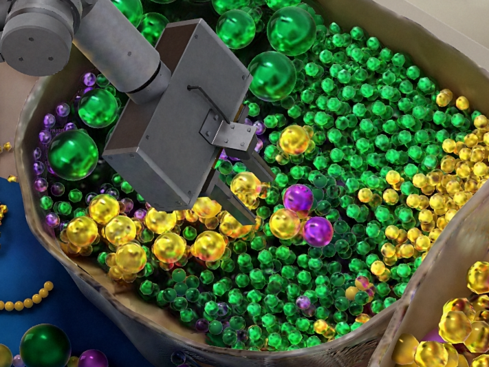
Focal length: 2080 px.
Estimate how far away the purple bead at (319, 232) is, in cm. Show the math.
Actual size ≈ 3.0 cm
Endpoints: (302, 232), (333, 232)
Apparent size = 333 - 302 = 31 px
Distance = focal length × actual size / apparent size = 2080 × 3.0 / 31 = 201.3 cm
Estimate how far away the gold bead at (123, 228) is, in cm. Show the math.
Actual size ≈ 2.9 cm
Endpoints: (105, 234), (134, 225)
Apparent size = √((134 - 105)² + (234 - 225)²) = 30 px
Distance = focal length × actual size / apparent size = 2080 × 2.9 / 30 = 201.1 cm
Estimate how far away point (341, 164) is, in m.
2.08
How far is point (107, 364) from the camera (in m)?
2.02
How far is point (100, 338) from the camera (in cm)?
206.2
